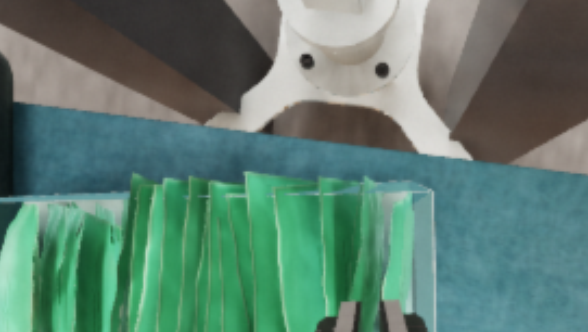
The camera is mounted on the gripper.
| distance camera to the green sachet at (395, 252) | 19 cm |
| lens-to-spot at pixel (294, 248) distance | 20 cm |
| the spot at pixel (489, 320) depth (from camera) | 25 cm |
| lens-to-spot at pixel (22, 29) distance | 58 cm |
